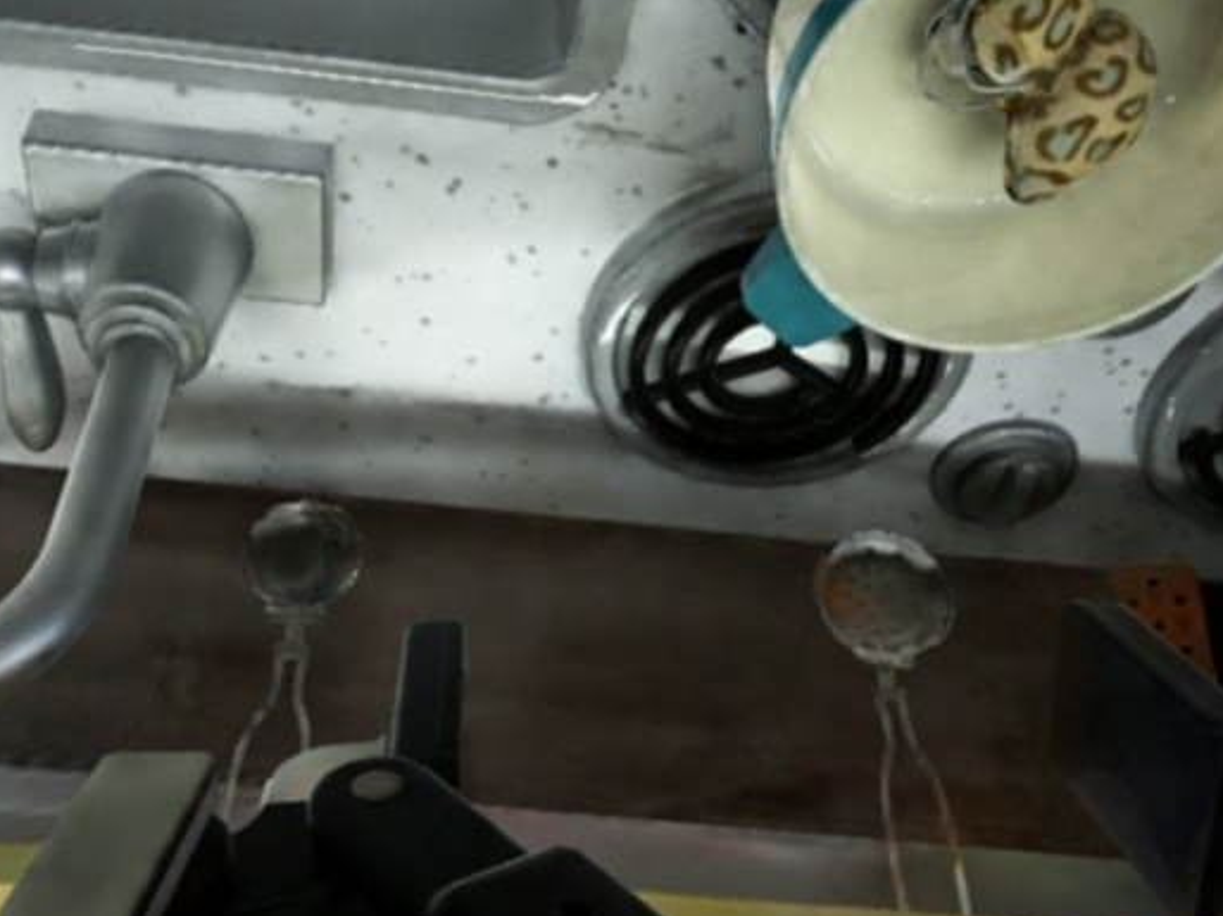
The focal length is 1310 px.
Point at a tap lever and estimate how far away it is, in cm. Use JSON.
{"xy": [8, 279], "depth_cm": 38.1}
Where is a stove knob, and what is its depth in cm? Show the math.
Pixel: (1005, 498)
Edge pixels: (966, 511), (1049, 458)
Size in the image = sqrt((1049 - 966)^2 + (511 - 458)^2) = 98 px
Actual size: about 3.5 cm
Distance from the camera = focal length * actual size / size in the image = 1310 * 3.5 / 98 = 46.8 cm
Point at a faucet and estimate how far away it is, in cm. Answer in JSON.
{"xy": [141, 270], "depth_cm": 36.1}
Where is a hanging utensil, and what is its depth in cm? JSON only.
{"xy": [857, 607], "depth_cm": 43.9}
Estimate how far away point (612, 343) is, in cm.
44.1
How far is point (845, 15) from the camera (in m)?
0.282
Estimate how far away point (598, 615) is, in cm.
50.3
